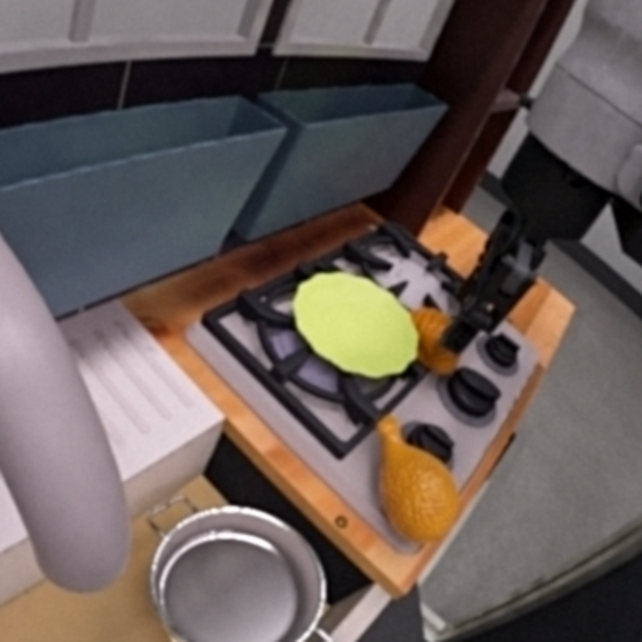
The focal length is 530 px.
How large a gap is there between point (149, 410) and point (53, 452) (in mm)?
260

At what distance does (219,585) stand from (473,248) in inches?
20.79

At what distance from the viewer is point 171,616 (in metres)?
0.29

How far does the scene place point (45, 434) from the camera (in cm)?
8.5

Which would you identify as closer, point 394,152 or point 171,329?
point 171,329

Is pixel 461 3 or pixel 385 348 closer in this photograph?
pixel 385 348

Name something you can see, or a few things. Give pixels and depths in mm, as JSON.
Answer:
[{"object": "silver metal pot", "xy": [222, 554], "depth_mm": 335}, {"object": "yellow green plate", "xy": [374, 343], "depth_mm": 415}, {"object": "orange brown chicken drumstick", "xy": [414, 478], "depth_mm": 316}, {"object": "knob", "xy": [473, 403], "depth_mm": 427}]

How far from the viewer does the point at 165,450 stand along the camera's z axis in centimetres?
32.0

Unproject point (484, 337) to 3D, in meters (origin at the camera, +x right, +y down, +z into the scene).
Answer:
(0.166, 0.019, 0.523)

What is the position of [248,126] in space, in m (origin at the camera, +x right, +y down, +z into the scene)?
(-0.046, -0.129, 0.334)

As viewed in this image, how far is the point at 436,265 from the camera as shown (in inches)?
21.60

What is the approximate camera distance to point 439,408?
16.90 inches

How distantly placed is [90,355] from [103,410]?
45 millimetres

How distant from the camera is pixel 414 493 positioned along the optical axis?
1.017 feet

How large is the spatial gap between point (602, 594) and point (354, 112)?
1.821ft

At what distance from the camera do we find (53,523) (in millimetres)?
89

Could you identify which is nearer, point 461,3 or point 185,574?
point 185,574

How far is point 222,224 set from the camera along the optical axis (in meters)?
0.36
